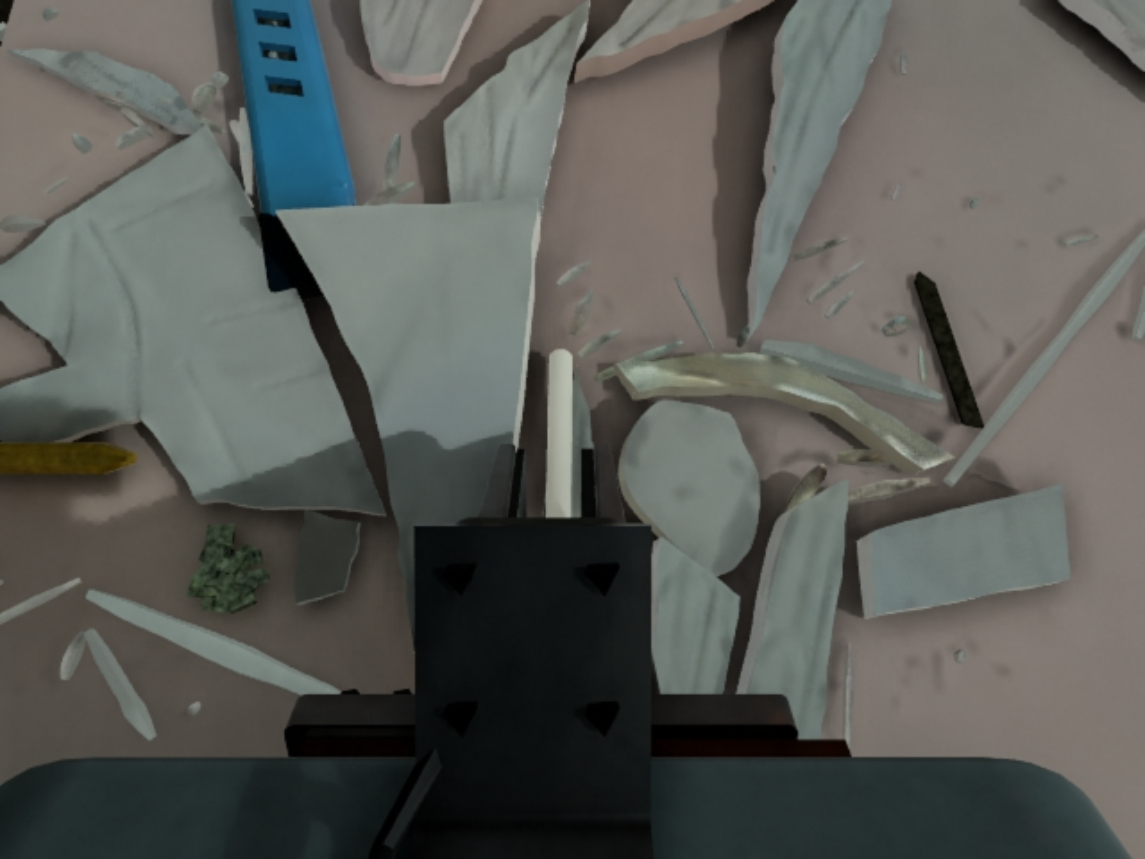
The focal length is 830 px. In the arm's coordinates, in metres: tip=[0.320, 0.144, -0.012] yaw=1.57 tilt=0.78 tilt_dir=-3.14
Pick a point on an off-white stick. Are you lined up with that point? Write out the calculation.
Off-white stick: at (559, 471)
Going straight down, the gripper lands at: (556, 510)
Error right in the image ≈ 0.001 m
Error up in the image ≈ 0.011 m
Image right, in the arm's axes = (cos(yaw), sin(yaw)) = (cos(1.57), sin(1.57)) = (0.001, 1.000)
Image up, in the arm's axes = (-sin(yaw), cos(yaw)) = (-1.000, 0.001)
Move = error right × image right + error up × image up = 0.001 × (0.001, 1.000) + 0.011 × (-1.000, 0.001) = (-0.011, 0.001) m
New position = tip + move = (0.320, 0.144) + (-0.011, 0.001) = (0.309, 0.145) m
Length of the move = √((-0.011)² + 0.001²) = 0.011 m
Lined up (within 0.02 m)? 0.011 < 0.02, so yes
